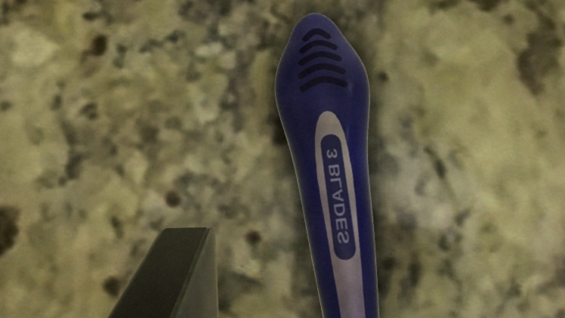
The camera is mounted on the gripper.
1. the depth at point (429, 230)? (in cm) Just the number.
13.1
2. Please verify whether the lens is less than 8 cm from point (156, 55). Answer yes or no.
No.
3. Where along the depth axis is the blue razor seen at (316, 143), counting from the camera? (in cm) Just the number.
11.8
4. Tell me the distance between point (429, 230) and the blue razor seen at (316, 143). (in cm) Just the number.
3.6
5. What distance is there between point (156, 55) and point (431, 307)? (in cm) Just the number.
8.7
